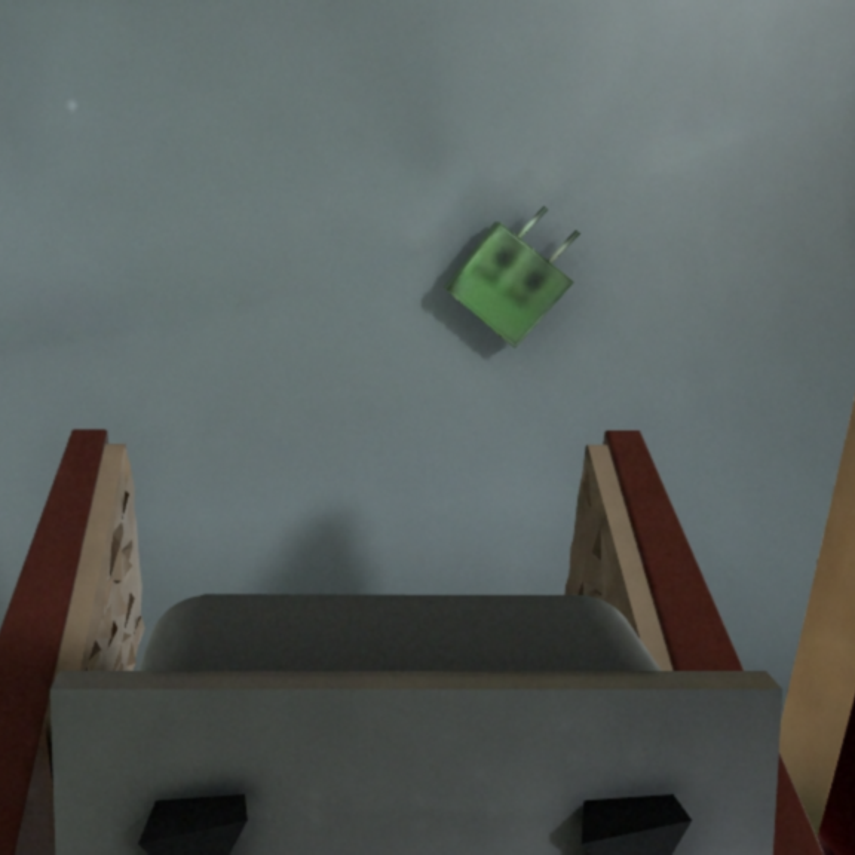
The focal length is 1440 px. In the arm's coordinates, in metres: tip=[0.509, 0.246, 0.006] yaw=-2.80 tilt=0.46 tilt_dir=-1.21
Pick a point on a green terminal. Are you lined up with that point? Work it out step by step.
Green terminal: pixel (518, 272)
Where the gripper would land: (349, 448)
Offset right in the image: about 0.022 m
Offset up in the image: about 0.024 m
Image right, in the arm's axes = (cos(yaw), sin(yaw)) = (cos(-2.80), sin(-2.80)) = (-0.942, -0.335)
Image up, in the arm's axes = (-sin(yaw), cos(yaw)) = (0.335, -0.942)
Move = offset right * image right + offset up * image up = 0.022 * (-0.942, -0.335) + 0.024 * (0.335, -0.942) = (-0.013, -0.030) m
Target = tip + move = (0.509, 0.246) + (-0.013, -0.030) = (0.496, 0.216) m
Length of the move = sqrt((-0.013)^2 + (-0.030)^2) = 0.033 m
Lined up (within 0.02 m)? 0.033 >= 0.02, so no
